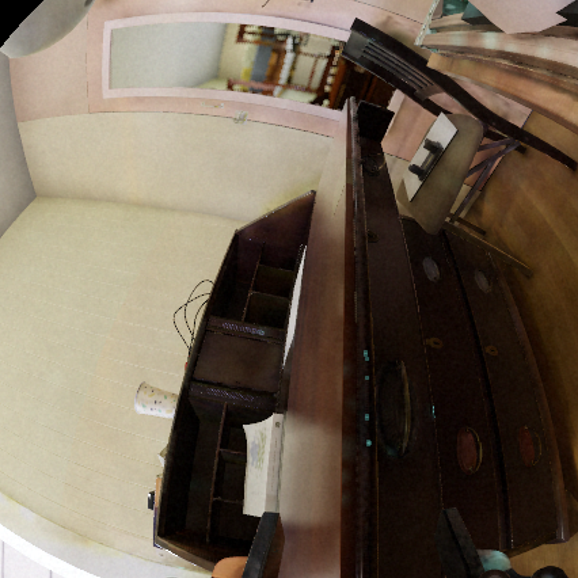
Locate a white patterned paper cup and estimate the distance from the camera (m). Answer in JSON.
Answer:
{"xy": [148, 402], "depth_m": 0.657}

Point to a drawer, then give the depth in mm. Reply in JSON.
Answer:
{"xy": [512, 411], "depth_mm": 503}

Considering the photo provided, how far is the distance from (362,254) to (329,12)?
1.128 m

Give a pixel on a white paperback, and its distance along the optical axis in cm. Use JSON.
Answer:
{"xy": [267, 442], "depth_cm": 51.2}

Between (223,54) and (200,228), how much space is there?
85.4 centimetres

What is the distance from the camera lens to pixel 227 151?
130.0 cm

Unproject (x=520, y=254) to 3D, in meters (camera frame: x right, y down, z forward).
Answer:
(0.867, -0.155, 0.895)

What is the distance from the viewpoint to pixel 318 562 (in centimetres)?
14.0

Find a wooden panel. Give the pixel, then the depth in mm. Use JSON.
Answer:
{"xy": [318, 517], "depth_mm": 164}

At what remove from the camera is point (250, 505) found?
48.6cm

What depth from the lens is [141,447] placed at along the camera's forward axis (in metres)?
0.823

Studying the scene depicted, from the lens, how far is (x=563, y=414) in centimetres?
54.3

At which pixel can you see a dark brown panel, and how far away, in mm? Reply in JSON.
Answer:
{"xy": [225, 358], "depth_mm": 778}

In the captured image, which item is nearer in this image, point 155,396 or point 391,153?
point 155,396

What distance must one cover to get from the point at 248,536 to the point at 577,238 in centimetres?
137.8

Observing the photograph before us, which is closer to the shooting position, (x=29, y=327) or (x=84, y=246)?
(x=29, y=327)

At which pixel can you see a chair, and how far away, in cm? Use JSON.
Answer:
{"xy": [449, 186], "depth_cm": 71.5}

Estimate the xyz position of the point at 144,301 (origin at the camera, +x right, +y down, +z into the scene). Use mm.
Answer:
(-617, 42, 1181)

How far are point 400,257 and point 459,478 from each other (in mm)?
431

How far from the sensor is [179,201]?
1.538 m

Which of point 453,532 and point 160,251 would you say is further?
point 160,251

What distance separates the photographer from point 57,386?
34.70 inches

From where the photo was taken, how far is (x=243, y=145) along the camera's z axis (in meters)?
1.272
